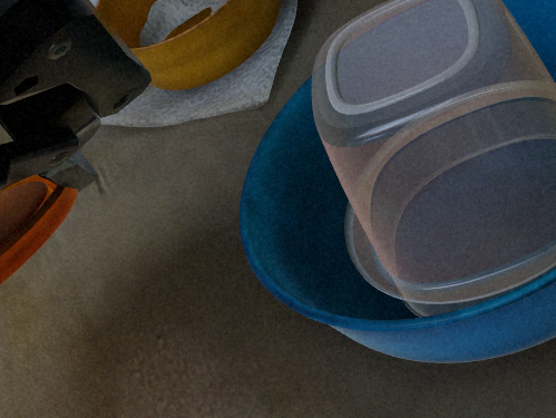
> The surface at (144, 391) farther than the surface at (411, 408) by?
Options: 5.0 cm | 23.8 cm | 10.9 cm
5.0 cm
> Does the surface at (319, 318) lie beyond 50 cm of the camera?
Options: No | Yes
No
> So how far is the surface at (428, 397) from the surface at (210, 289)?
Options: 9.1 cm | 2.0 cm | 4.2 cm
9.1 cm
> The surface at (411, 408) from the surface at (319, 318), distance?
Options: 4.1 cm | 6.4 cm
4.1 cm
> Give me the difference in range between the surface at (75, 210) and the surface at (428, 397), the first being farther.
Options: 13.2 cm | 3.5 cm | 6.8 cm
13.2 cm
